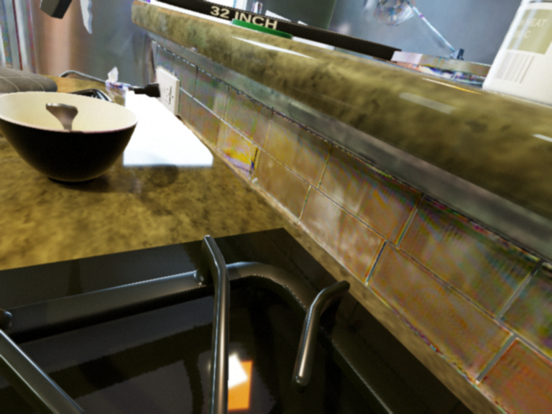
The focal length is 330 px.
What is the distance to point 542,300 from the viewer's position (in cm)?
18.2

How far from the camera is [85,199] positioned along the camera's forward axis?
0.977ft

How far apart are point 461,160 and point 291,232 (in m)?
0.190

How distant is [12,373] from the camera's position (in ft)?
0.338

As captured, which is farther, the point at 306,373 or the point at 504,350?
the point at 504,350

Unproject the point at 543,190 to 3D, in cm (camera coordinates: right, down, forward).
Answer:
(11.7, -0.7, 14.2)

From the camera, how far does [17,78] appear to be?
0.474 metres

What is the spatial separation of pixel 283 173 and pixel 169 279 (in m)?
0.205

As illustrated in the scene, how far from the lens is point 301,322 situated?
0.742 ft

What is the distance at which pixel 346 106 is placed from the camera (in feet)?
0.741

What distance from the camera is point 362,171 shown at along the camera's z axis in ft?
0.898

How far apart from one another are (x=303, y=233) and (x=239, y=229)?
0.069 m

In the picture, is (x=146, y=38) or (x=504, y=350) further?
(x=146, y=38)

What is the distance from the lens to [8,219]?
250mm

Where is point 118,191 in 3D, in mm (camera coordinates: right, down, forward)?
(-156, -15, 323)

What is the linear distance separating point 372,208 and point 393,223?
23mm

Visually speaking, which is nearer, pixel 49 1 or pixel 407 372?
pixel 407 372

